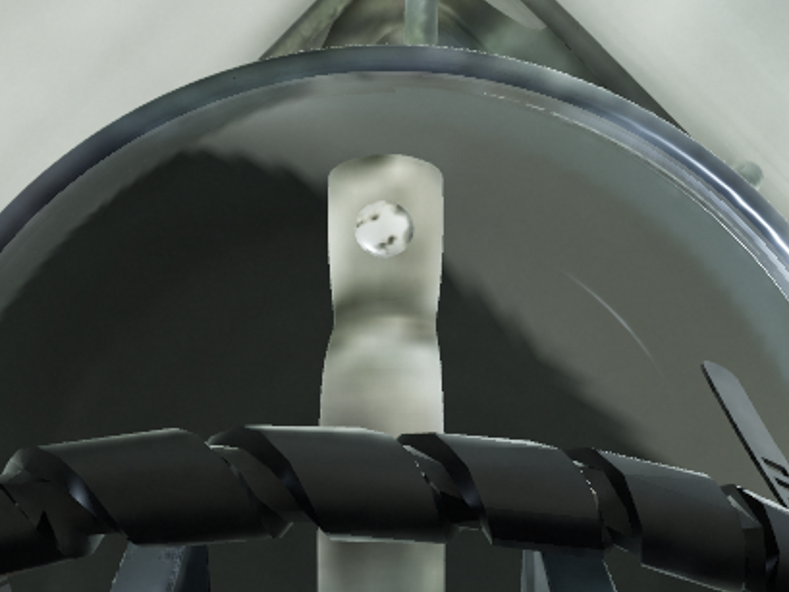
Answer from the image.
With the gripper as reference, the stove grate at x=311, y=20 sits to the left.
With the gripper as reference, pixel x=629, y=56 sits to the right.
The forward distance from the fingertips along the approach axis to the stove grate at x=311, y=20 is 19.0 cm.
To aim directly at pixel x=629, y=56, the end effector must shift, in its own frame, up.
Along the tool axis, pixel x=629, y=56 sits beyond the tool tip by 18.8 cm.
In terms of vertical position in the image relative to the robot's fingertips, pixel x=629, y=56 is further up.
